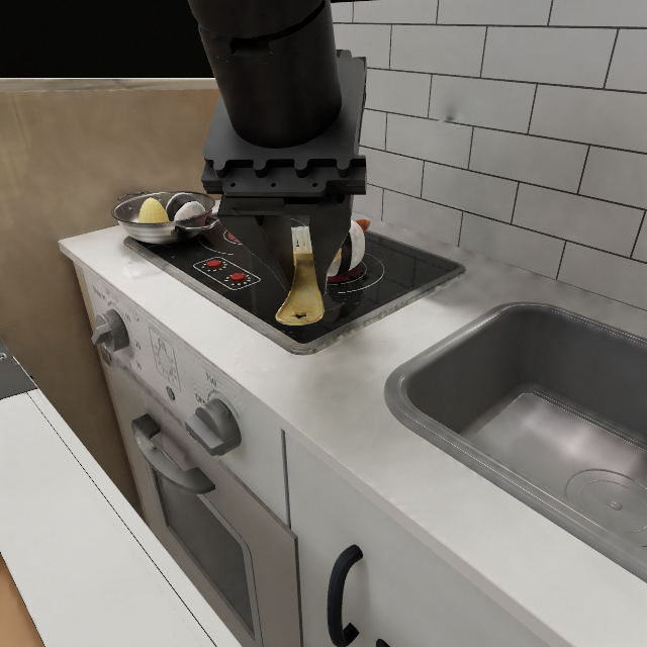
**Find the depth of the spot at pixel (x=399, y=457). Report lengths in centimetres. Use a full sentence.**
Along the camera's viewing axis, the spot at pixel (x=399, y=457) is 26.2 cm out.

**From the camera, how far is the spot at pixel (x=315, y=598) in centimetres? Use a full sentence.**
Along the camera's viewing axis, the spot at pixel (x=315, y=598) is 36.6 cm out.

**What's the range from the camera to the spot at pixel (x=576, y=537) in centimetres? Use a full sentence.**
The camera sees the spot at pixel (x=576, y=537) at a depth of 22.2 cm.

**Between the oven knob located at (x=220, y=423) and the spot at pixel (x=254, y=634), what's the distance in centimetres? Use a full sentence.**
The oven knob located at (x=220, y=423) and the spot at pixel (x=254, y=634) sit about 29.6 cm from each other.

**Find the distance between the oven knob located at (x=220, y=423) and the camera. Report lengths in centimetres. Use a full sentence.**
The range from the camera to the oven knob located at (x=220, y=423) is 35.1 cm.

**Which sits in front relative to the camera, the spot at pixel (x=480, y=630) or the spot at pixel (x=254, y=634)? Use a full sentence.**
Between the spot at pixel (x=480, y=630) and the spot at pixel (x=254, y=634), the one that comes first in depth is the spot at pixel (x=480, y=630).

